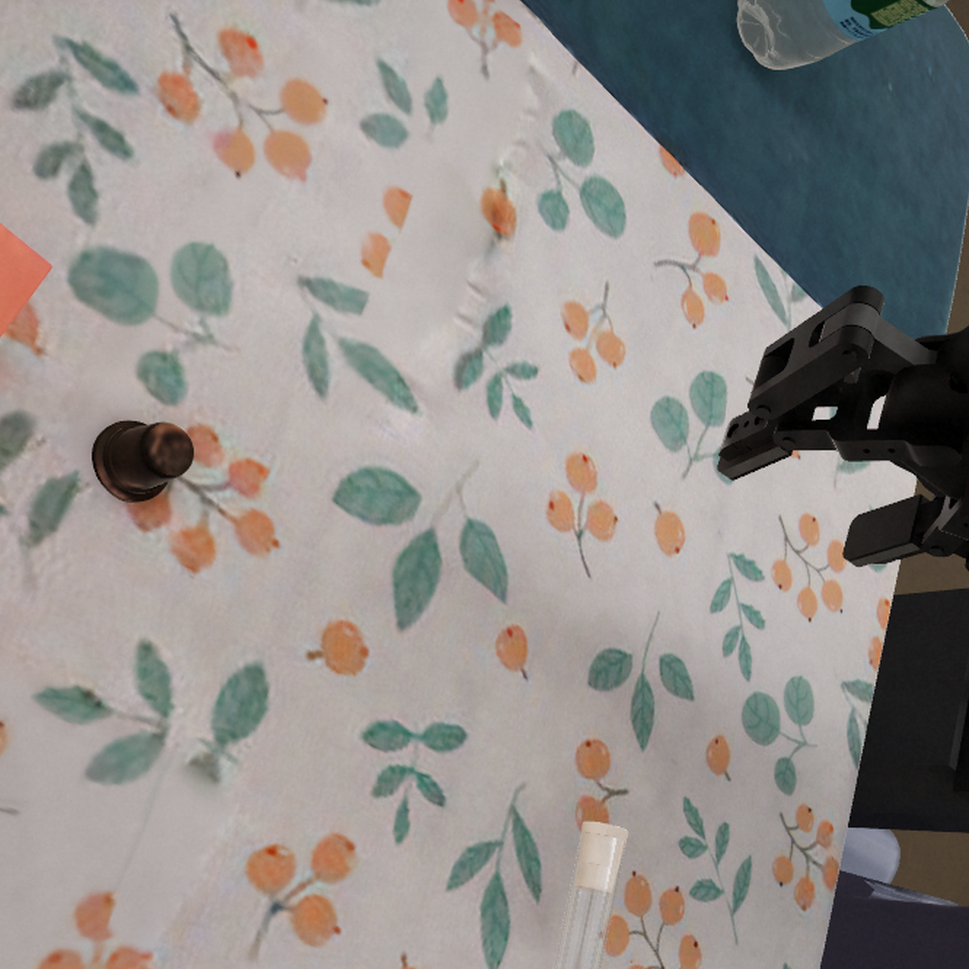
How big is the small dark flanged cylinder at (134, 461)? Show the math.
True size ≈ 4.0 cm
Endpoints: (92, 461), (191, 461)
Size in the image = 191 - 92 = 99 px
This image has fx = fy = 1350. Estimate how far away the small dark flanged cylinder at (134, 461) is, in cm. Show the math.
Distance from the camera = focal length × true size / size in the image = 1350 × 4.0 / 99 = 54.5 cm
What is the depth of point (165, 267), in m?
0.545
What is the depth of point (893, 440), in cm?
45.5
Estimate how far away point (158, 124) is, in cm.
55.3
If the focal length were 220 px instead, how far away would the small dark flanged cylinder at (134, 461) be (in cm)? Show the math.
Distance from the camera = focal length × true size / size in the image = 220 × 4.0 / 99 = 8.9 cm
